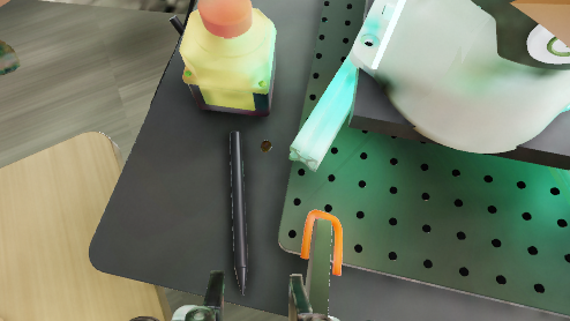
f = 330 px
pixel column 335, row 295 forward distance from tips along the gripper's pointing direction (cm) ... 8.1
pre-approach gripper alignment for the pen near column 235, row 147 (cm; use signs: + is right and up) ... -2.4, 6.6
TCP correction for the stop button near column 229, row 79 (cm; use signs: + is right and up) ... -2.7, 12.4
